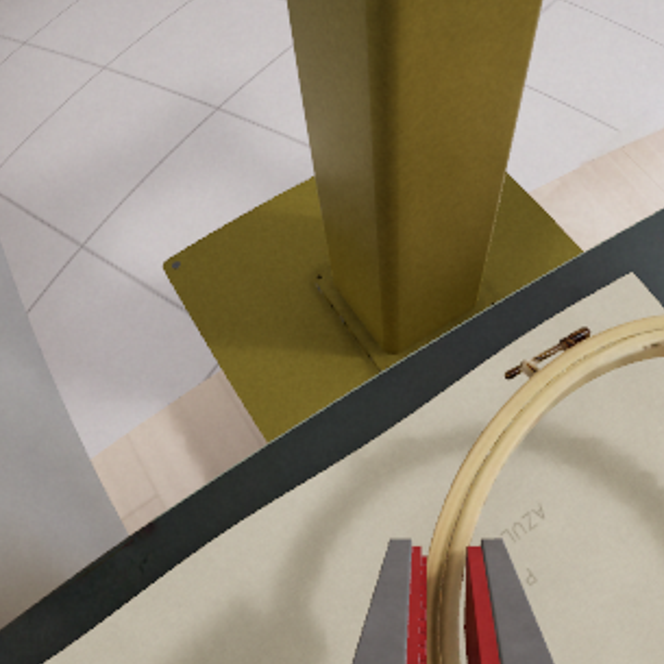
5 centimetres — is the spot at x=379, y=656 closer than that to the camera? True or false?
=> false
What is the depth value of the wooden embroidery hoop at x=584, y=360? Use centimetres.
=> around 13.8 centimetres
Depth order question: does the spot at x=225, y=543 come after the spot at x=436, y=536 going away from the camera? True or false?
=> true
